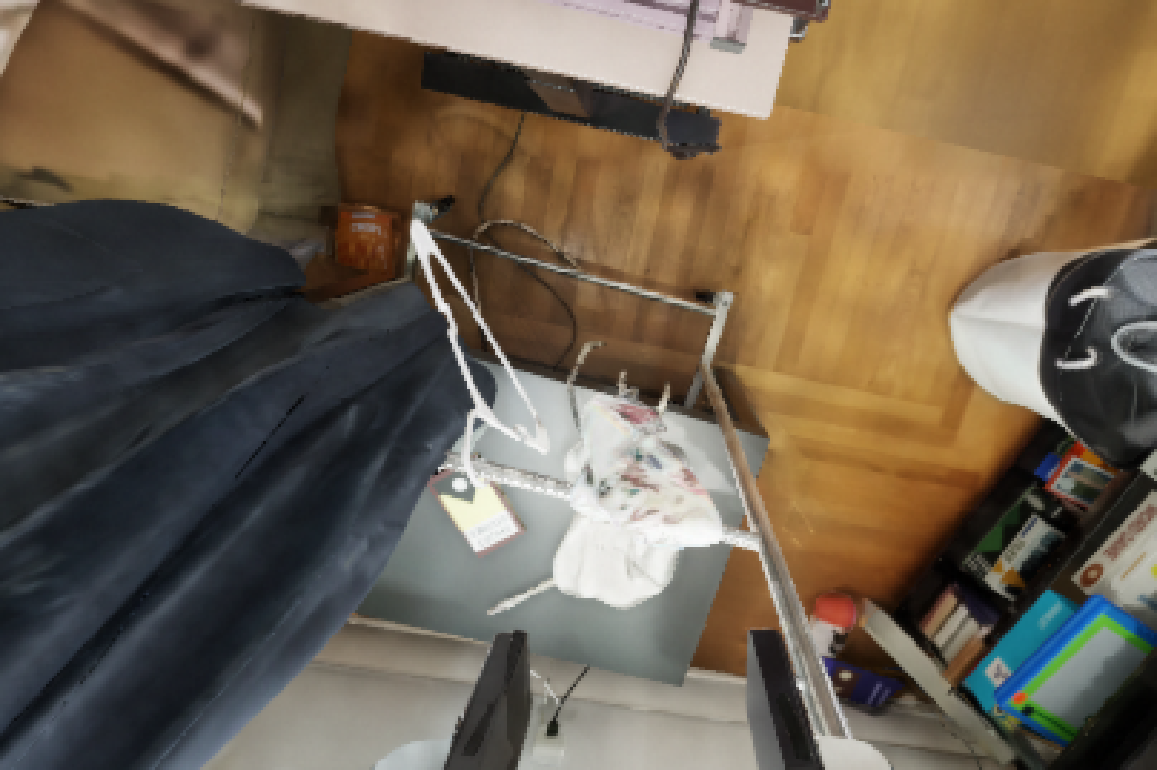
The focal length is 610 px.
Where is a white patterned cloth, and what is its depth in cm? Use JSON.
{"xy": [614, 473], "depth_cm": 67.1}
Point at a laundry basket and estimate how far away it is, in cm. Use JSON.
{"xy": [1023, 339], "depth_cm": 127.7}
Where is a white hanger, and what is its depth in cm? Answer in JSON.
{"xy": [419, 239], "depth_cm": 69.1}
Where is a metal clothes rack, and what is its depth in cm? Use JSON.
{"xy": [797, 628], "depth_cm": 53.4}
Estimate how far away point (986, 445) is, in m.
1.607
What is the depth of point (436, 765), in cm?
9.8
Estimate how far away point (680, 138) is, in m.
1.293
